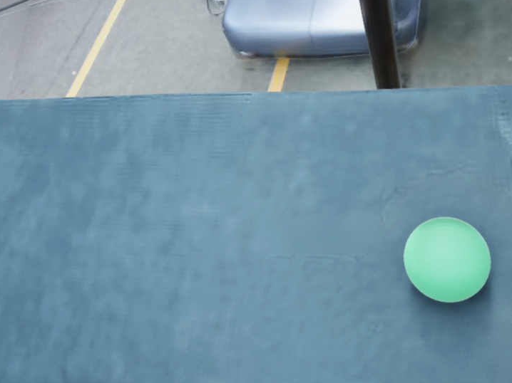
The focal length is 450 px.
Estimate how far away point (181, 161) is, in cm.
46.3
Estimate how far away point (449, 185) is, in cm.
38.1
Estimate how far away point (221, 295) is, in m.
0.383
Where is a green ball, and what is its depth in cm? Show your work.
Location: (431, 260)
Edges: (418, 288), (476, 230)
Span in the image = √((476 - 418)² + (288 - 230)²) = 82 px
Physical span ≈ 5.6 cm
Distance from the camera = focal length · physical span / span in the image = 450 · 5.6 / 82 = 30.7 cm
